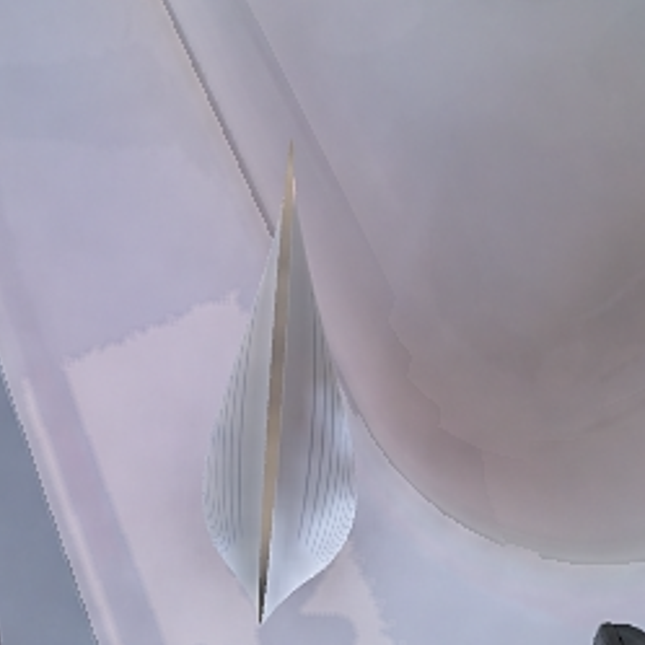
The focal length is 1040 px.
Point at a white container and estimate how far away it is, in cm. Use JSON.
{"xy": [273, 384], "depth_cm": 10.9}
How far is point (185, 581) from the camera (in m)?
0.223
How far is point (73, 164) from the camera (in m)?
0.259
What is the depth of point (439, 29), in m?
0.426
